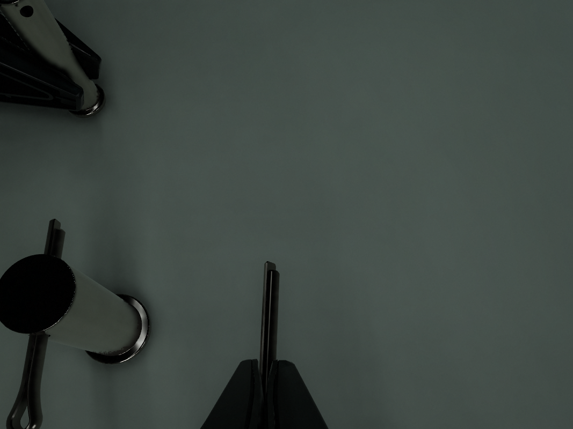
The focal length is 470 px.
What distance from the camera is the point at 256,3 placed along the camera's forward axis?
233 mm

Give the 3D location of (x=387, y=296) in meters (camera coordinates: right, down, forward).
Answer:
(0.038, 0.031, 0.181)

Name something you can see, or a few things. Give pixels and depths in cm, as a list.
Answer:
- cotter pin (30,393): 11.0 cm
- silver metal pin (68,298): 11.4 cm

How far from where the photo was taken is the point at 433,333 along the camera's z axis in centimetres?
17.6

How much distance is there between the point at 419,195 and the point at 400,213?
0.038ft

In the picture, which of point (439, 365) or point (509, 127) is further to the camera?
point (509, 127)

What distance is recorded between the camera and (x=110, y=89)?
213 mm

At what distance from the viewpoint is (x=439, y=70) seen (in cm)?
22.0

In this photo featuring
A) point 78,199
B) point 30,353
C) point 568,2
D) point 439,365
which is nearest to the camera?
point 30,353

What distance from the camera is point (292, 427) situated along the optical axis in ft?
0.222

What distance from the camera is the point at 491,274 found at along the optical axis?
185 mm

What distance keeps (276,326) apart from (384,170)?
0.118 metres

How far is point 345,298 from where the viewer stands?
7.11 inches

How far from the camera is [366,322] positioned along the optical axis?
0.178 metres

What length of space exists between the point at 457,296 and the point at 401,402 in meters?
0.045

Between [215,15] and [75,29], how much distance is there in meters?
0.067

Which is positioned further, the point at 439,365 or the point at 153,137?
the point at 153,137

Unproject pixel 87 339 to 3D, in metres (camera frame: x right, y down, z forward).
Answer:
(-0.057, 0.036, 0.134)
